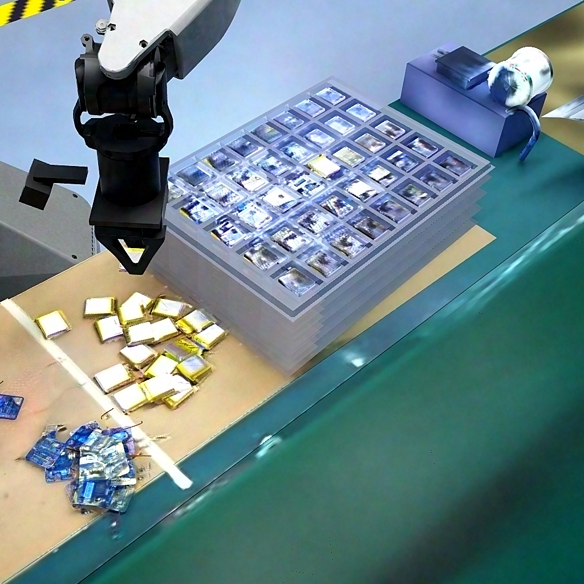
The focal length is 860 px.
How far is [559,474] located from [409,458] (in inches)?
6.28

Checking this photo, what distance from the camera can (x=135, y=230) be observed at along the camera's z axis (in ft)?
2.715

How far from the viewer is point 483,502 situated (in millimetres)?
877

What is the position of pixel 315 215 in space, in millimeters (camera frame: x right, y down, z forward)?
(27, -88, 1000)

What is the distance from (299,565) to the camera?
81.6 cm

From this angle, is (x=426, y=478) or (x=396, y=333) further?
(x=396, y=333)

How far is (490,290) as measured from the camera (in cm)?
109.2

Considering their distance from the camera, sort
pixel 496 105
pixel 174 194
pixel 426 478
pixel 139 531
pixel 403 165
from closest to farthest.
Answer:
pixel 139 531, pixel 426 478, pixel 174 194, pixel 403 165, pixel 496 105

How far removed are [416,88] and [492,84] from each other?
5.21 inches

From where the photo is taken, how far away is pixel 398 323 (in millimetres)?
1039

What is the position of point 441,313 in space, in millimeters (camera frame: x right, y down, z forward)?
(184, 26, 1057)

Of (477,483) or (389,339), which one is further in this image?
(389,339)

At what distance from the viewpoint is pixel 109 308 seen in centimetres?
101.4

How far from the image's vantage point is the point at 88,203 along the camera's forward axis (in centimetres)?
176.8

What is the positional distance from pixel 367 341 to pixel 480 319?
0.490 ft

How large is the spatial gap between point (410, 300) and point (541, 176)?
344 millimetres

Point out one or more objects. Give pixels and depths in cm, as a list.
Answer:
- white battery [138, 314]: 100.3 cm
- circuit board [120, 457]: 85.3 cm

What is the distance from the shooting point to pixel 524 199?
1.222 meters
